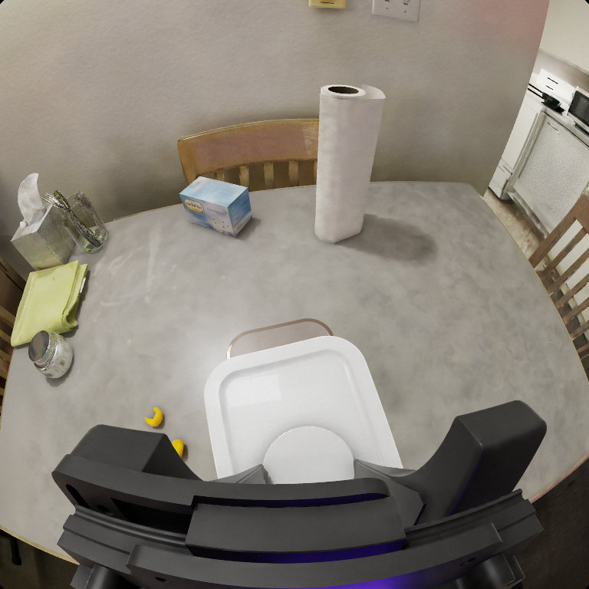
Tell me the distance from the camera to the yellow green cloth at (50, 307). (Unit: inches) Just the number. Answer: 17.1
Depth to the chair at (563, 226), please. (Unit: inches) Just the number. Answer: 24.4
what depth is the light blue tea box at (230, 207) at
(Unit: inches) Just the number. Answer: 19.5
